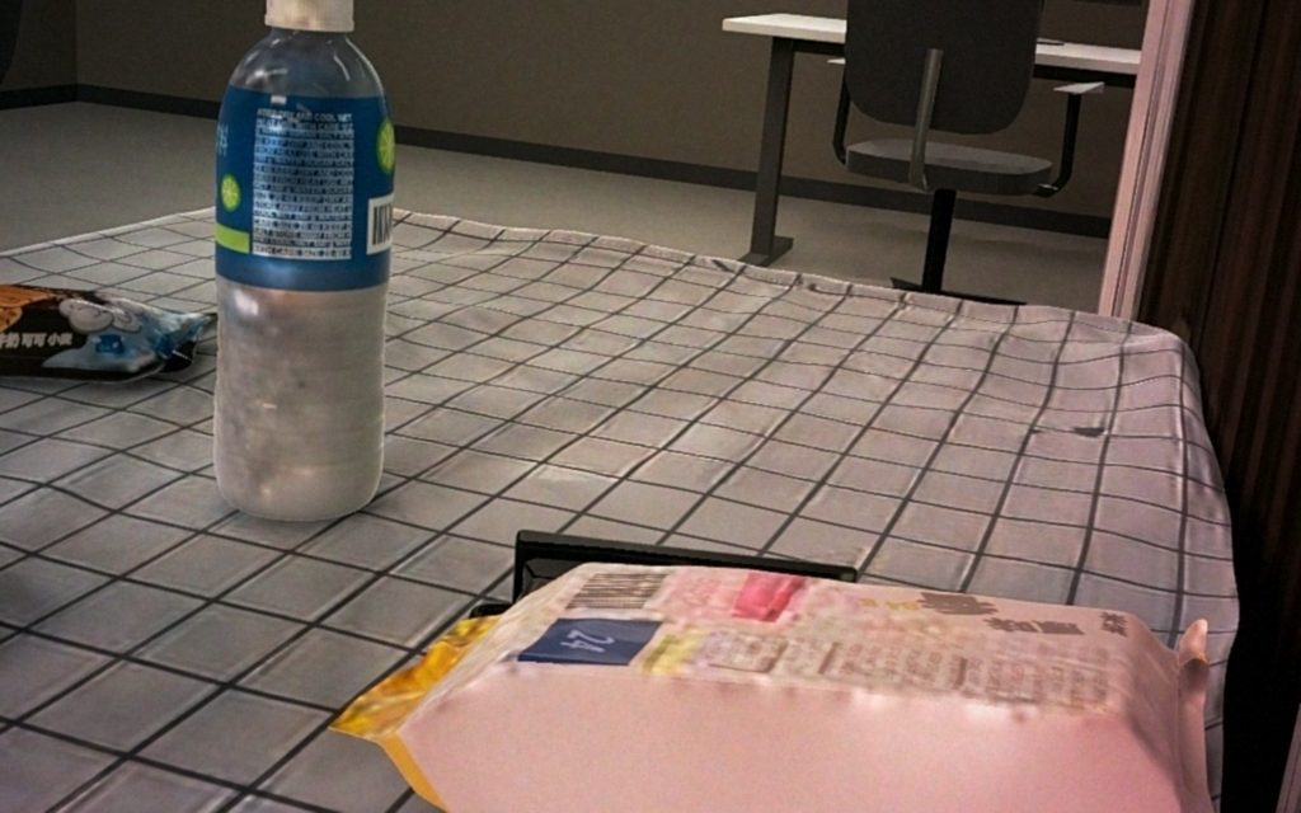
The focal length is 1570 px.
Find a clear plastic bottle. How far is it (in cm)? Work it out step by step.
Pixel: (295, 295)
Opposite edges: (299, 520), (307, 30)
Size in the image = √((307 − 299)² + (520 − 30)²) = 490 px
True size ≈ 17.9 cm
Depth = focal length × true size / size in the image = 1570 × 17.9 / 490 = 57.4 cm
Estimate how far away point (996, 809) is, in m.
0.391
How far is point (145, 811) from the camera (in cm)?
40.4
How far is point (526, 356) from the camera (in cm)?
85.7
